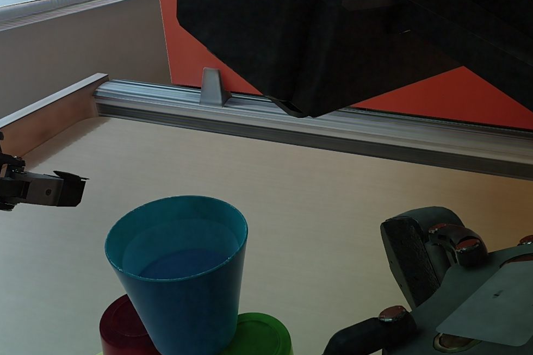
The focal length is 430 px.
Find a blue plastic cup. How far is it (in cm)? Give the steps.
Location: (171, 254)
Edges: (155, 200), (231, 340)
Size in pixels = √((231 − 155)² + (340 − 200)²) = 159 px
Actual size ≈ 9.8 cm
Distance from the camera = focal length × actual size ÷ size in pixels = 430 × 9.8 ÷ 159 = 26.5 cm
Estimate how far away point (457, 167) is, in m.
0.836
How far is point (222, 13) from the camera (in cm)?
7.3
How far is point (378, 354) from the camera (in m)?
0.470
